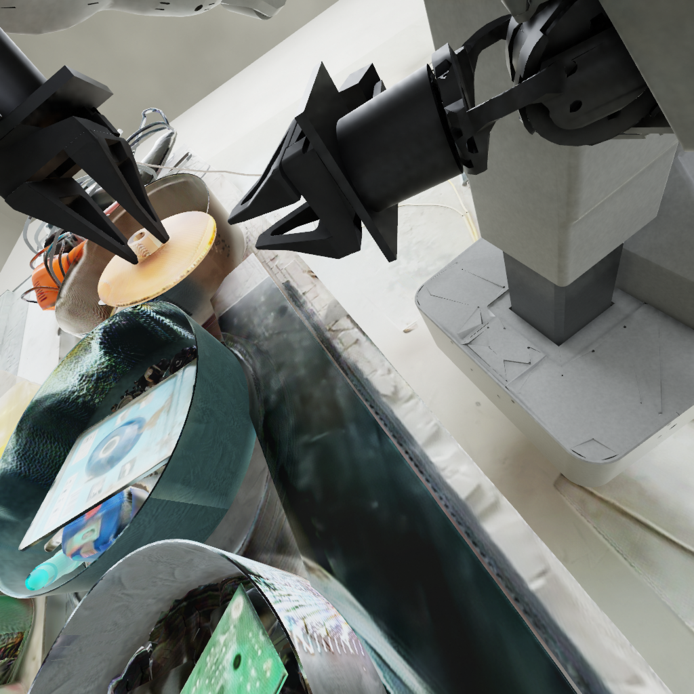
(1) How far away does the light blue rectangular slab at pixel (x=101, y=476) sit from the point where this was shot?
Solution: 36 cm
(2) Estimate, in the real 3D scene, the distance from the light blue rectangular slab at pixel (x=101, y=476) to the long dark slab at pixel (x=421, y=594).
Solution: 31 cm
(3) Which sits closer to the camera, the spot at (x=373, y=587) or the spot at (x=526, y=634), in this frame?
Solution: the spot at (x=526, y=634)
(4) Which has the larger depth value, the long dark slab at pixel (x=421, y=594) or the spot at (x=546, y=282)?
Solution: the spot at (x=546, y=282)
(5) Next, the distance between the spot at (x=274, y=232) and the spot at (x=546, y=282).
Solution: 44 cm
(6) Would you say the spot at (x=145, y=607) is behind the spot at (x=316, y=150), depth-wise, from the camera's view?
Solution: yes
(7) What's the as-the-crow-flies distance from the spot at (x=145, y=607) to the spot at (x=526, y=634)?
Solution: 28 cm
